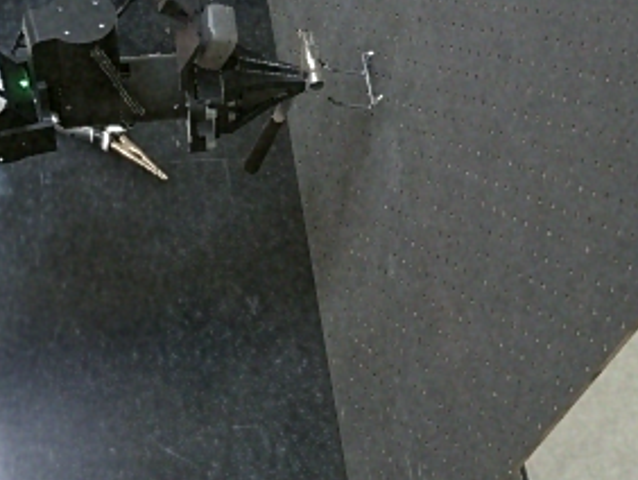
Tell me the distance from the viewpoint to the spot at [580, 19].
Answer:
That's 0.94 m.
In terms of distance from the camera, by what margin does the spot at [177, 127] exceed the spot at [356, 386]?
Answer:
The spot at [177, 127] sits 0.21 m further back.
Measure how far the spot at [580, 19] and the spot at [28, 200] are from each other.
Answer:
0.70 m
